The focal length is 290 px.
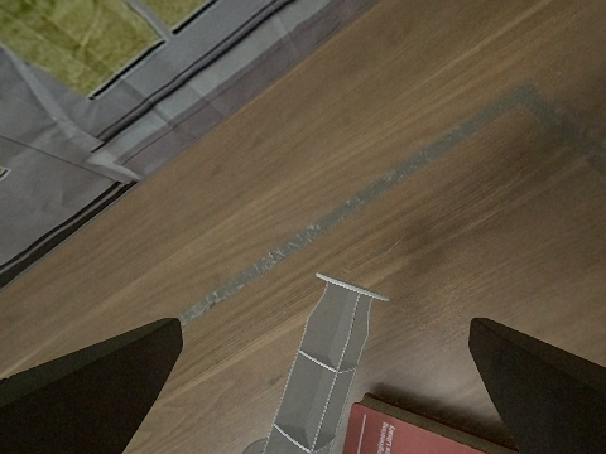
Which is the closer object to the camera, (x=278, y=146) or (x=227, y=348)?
(x=227, y=348)

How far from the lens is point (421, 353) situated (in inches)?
9.95

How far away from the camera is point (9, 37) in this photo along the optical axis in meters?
0.32

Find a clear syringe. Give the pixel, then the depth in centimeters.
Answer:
(328, 348), 18.5 centimeters

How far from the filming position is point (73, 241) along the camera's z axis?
57.1 centimetres

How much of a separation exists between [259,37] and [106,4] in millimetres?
160

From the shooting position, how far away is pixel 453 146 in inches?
11.39

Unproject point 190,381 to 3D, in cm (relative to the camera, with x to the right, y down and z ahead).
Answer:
(-13.0, 18.4, 36.6)

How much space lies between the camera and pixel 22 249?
56.4 centimetres

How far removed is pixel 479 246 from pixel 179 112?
17.05 inches

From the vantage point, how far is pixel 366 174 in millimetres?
330

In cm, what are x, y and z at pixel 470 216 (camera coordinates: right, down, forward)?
(16.4, -1.0, 26.3)

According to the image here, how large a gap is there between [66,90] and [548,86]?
20.82 inches

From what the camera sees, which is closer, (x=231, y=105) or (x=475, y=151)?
(x=475, y=151)

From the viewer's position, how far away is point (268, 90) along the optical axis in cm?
44.9

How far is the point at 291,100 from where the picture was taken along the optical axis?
16.57 inches

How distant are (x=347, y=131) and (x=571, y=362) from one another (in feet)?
1.12

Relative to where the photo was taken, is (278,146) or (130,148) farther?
(130,148)
